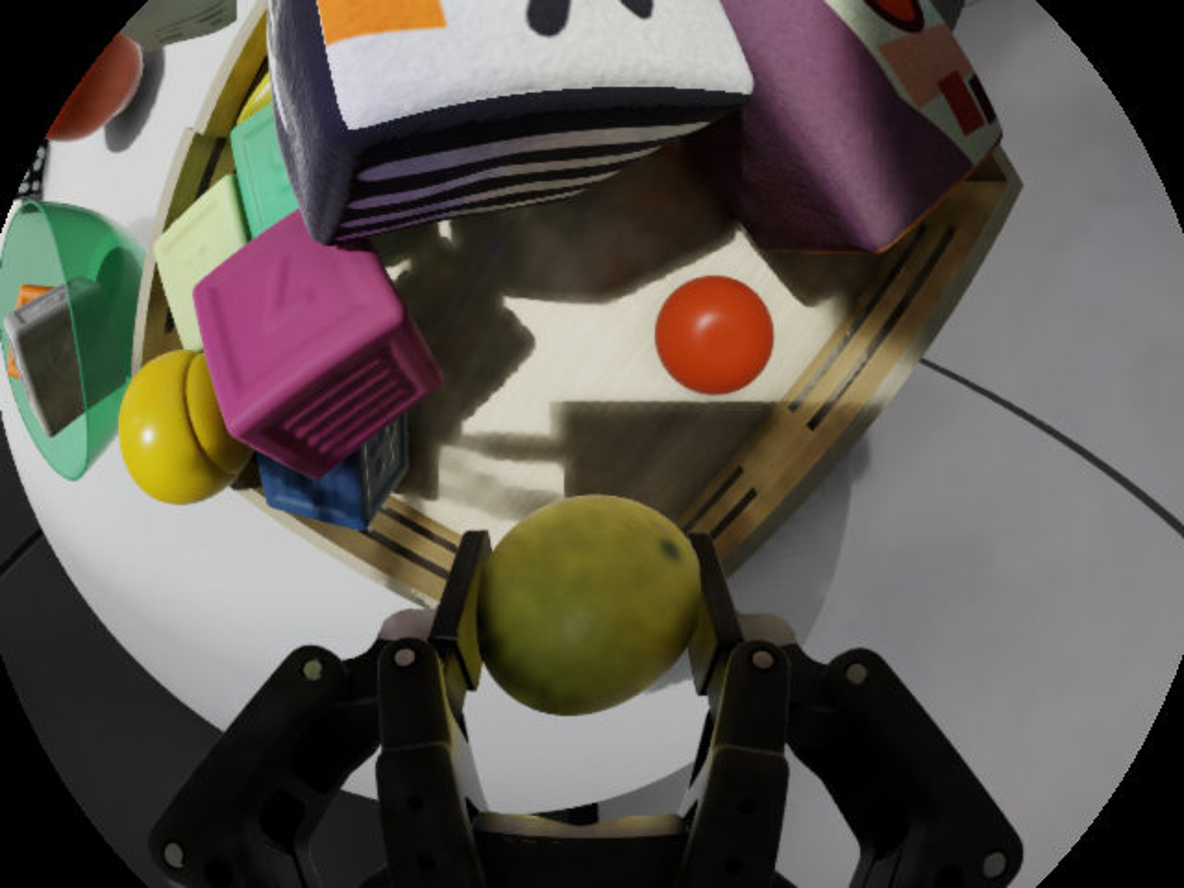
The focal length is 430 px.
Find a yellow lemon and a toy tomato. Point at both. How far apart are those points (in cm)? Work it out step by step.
Yellow lemon: pixel (611, 596), depth ≈ 7.7 cm
Toy tomato: pixel (703, 326), depth ≈ 13.5 cm
Difference across the image ≈ 7.5 cm
Depth difference = 13.5 − 7.7 = 5.8 cm
Straight-line distance = √(difference across the image² + depth difference²) = √(7.5² + 5.8²) = 9.5 cm
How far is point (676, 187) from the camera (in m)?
0.142
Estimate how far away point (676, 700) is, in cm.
29.0
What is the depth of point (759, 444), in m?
0.178
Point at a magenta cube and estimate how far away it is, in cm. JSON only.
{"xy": [324, 374], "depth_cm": 8.3}
